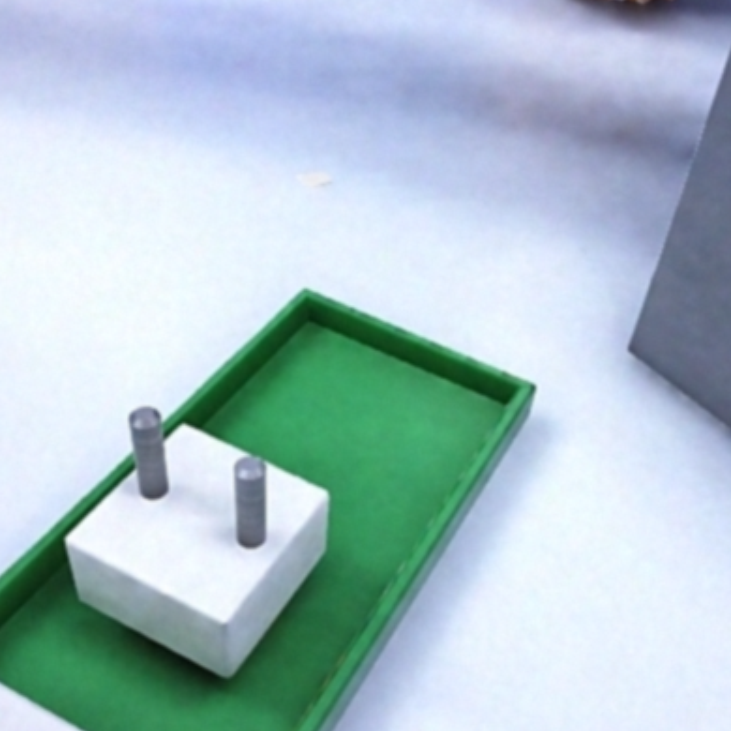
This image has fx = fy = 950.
From where the picture was taken, the round-pin plug at [220, 565] is about 126 millimeters away.
Pixel [340, 413] lies at roughly 177 millimeters from the camera.
Measured from the camera, pixel [113, 537] is 129 millimeters away.
The difference in camera distance, pixel [636, 285] minus pixel [248, 448], is 50 millimeters.
Of pixel [59, 306] and pixel [285, 553], the camera is closer to pixel [285, 553].
From the lens, pixel [274, 319] is about 187 millimeters away.
Measured point to point, pixel [113, 537] and the round-pin plug at [220, 565] are 15 millimeters apart.
